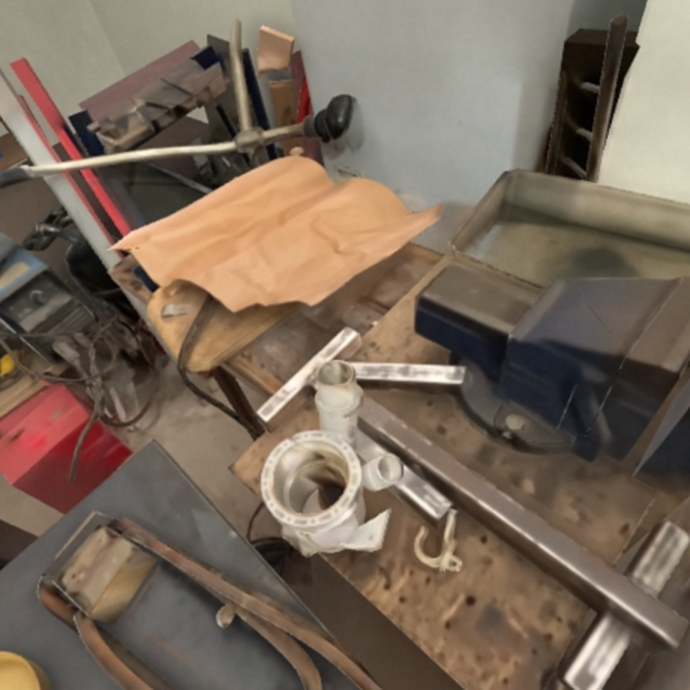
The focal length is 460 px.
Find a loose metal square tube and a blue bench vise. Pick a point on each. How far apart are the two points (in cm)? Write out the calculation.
Loose metal square tube: pixel (428, 383), depth ≈ 42.4 cm
Blue bench vise: pixel (609, 372), depth ≈ 30.5 cm
Gap across the image ≈ 9.4 cm
Depth gap = 42.4 - 30.5 = 11.9 cm
Distance = sqrt(gap across the image^2 + depth gap^2) = sqrt(9.4^2 + 11.9^2) = 15.2 cm
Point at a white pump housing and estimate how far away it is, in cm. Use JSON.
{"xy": [308, 507], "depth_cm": 40.0}
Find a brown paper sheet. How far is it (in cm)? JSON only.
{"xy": [299, 242], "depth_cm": 63.5}
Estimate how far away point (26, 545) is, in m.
0.815
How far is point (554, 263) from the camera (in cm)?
52.1
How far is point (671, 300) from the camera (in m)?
0.308
